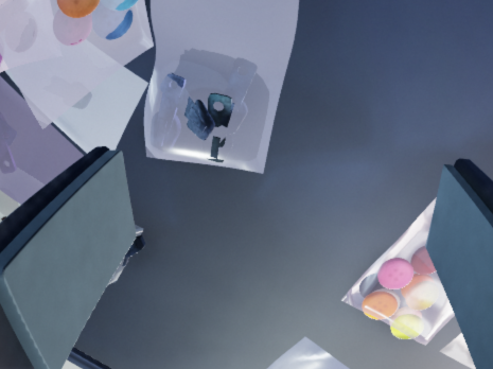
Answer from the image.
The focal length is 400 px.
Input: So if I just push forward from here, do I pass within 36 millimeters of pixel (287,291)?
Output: No.
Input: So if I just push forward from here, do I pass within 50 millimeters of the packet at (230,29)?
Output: Yes.
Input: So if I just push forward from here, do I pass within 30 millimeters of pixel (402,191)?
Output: No.
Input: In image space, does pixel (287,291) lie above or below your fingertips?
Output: Below.
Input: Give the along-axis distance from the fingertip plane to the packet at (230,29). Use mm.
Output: 57 millimeters.
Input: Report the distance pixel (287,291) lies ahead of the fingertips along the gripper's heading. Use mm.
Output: 59 millimeters.
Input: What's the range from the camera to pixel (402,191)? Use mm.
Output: 146 millimeters.
